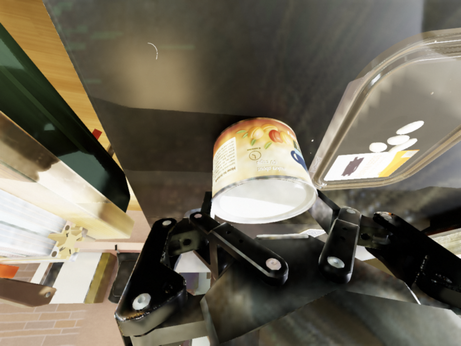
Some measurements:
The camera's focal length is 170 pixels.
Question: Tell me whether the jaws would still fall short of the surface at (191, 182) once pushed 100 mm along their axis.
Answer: No.

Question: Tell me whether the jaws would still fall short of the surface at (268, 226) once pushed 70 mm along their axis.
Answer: Yes.

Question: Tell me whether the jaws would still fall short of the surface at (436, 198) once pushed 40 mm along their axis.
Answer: Yes.

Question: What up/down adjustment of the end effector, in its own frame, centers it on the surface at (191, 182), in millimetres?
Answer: 11 mm down.

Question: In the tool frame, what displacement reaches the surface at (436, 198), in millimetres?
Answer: 324 mm right, 61 mm down, 99 mm forward.

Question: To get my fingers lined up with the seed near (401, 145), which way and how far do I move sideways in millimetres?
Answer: 140 mm right.

